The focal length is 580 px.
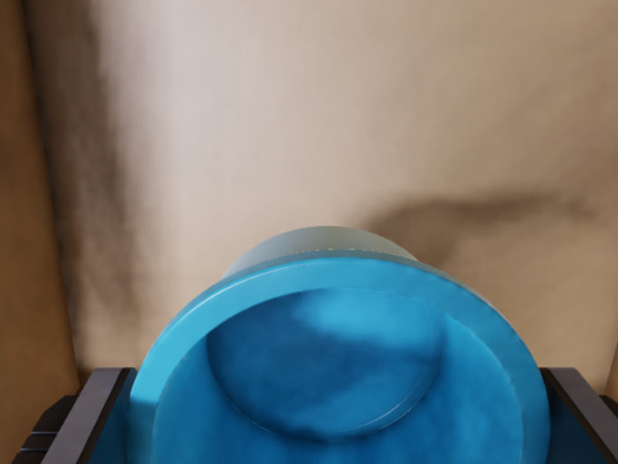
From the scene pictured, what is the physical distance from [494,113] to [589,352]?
0.304ft

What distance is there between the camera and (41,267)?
177 millimetres

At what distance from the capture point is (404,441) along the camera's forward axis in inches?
5.43

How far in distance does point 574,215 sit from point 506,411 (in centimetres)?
10.2

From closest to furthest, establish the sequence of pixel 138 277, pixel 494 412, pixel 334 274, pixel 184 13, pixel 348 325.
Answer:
pixel 334 274
pixel 494 412
pixel 348 325
pixel 184 13
pixel 138 277

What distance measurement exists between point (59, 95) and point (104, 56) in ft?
0.060

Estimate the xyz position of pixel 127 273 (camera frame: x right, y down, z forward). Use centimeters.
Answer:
(-6.1, 1.4, 19.3)

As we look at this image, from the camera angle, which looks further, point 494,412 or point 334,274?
point 494,412

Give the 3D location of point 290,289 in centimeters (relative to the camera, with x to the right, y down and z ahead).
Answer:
(-0.3, 0.9, 9.0)

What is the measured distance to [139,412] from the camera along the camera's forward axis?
97 millimetres

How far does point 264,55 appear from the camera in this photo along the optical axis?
0.171 metres

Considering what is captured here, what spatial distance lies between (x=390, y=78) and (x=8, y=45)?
10.6 cm

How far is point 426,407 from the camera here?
13.9 centimetres

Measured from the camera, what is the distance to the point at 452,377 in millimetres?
133

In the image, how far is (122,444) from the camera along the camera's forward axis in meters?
0.097

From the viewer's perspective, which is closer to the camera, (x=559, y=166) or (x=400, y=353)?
(x=400, y=353)

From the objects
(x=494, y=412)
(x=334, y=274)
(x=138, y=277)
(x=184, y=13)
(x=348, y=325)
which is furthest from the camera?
(x=138, y=277)

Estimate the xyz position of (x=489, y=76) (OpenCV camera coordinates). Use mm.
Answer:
(52, -45, 174)

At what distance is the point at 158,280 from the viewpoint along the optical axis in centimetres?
19.4

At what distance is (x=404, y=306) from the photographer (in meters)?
0.135

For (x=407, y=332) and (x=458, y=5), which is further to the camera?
(x=458, y=5)

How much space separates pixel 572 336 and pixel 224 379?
0.128 meters

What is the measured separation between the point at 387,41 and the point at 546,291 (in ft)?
0.318
